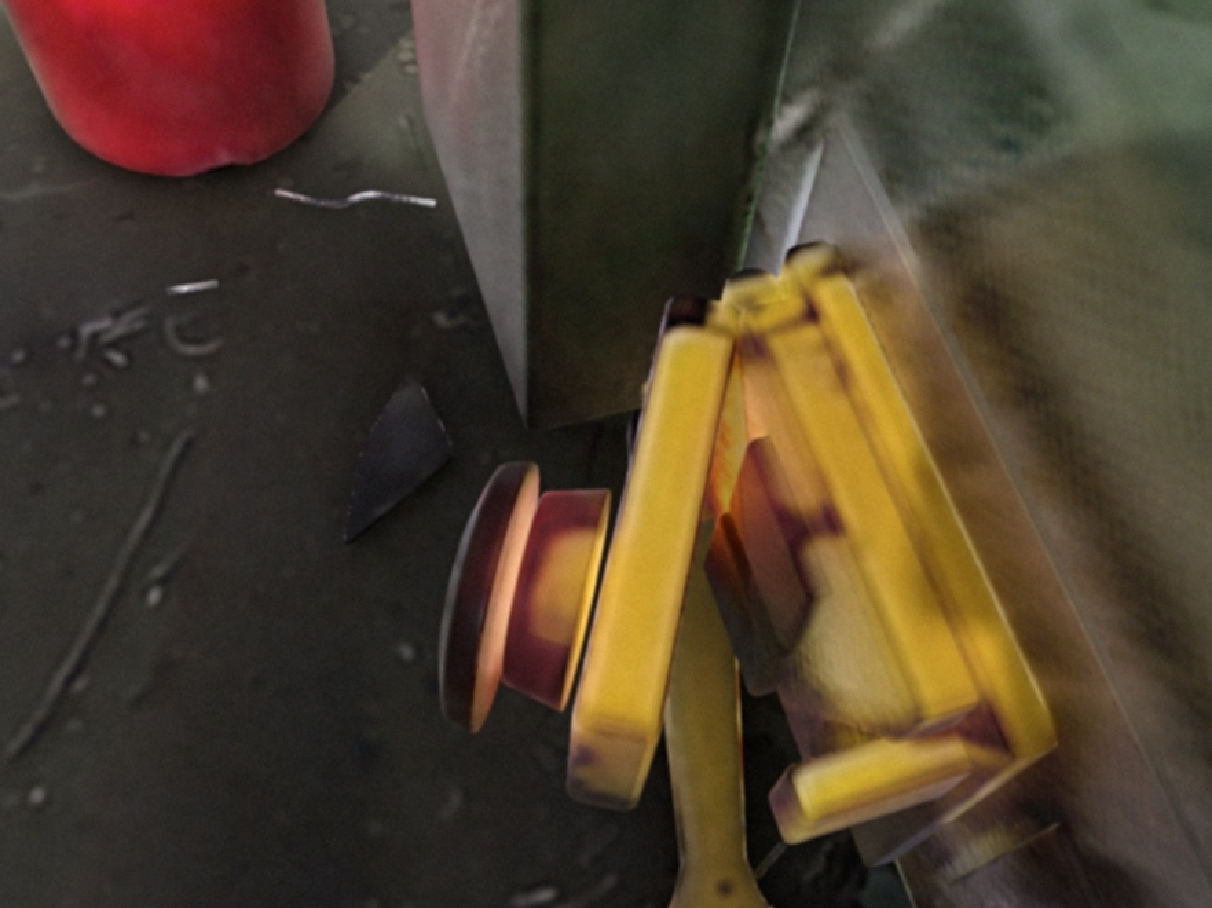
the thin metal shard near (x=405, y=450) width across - 1.5 centimetres.
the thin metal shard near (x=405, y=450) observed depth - 25.4 centimetres.
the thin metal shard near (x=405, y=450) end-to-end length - 3.4 centimetres.
